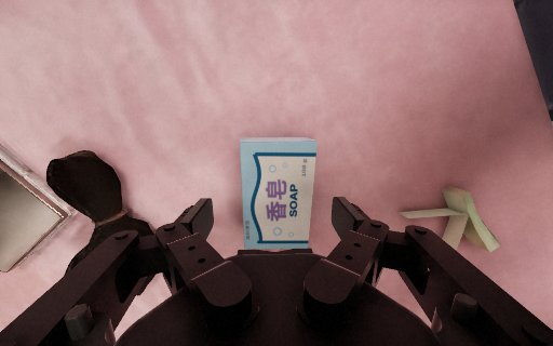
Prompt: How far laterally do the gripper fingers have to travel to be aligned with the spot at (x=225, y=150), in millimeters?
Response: left by 45

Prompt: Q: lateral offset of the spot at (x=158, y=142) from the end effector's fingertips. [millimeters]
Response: left by 107

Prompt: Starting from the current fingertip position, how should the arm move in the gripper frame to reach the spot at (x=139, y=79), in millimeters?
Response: left by 115; up by 96; forward by 56

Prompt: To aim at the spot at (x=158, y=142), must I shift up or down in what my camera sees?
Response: up

